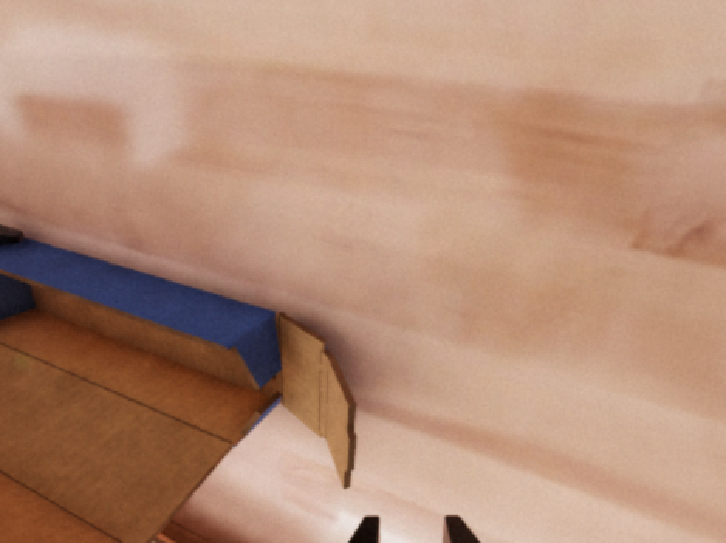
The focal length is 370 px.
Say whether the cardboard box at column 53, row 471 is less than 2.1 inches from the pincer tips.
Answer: no
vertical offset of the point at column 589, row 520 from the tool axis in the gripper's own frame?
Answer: down 1.0 inches
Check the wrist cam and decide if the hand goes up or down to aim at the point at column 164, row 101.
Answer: up
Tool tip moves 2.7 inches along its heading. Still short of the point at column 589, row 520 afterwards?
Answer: no
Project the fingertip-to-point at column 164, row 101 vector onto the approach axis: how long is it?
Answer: roughly 2.2 inches
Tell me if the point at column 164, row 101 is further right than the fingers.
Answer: no
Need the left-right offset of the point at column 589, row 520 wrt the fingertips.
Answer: right 2.7 inches
